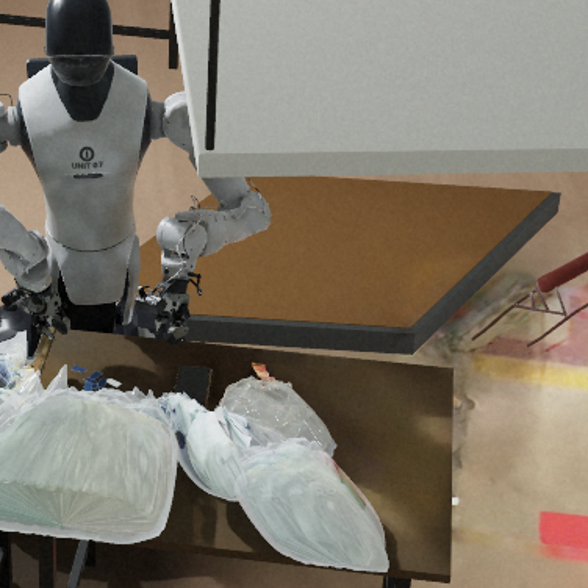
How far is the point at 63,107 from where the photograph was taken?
442.5cm

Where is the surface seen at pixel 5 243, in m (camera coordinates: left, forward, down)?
(0.664, 4.309, -0.117)

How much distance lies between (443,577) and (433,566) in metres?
0.033

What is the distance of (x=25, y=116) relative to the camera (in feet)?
14.578

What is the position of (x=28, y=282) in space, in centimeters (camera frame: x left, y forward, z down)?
(62.2, 439.3, -2.8)

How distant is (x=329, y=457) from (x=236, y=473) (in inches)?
8.87

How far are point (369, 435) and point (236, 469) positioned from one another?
0.451 metres

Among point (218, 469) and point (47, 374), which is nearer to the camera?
point (218, 469)

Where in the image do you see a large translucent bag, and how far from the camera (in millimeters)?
(93,438), 4127 millimeters

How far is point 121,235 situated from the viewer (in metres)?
4.710

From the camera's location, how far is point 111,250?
15.464 feet

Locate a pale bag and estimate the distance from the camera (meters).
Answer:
[282, 487], 4.115 meters

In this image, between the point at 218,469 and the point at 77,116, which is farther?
the point at 77,116

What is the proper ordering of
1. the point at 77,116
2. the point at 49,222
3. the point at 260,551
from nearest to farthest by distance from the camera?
the point at 260,551
the point at 77,116
the point at 49,222

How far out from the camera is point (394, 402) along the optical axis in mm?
4580

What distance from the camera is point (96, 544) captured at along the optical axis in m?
5.027

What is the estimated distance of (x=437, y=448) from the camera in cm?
445.1

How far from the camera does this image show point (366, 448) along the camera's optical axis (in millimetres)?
4437

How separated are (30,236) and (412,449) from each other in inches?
40.52
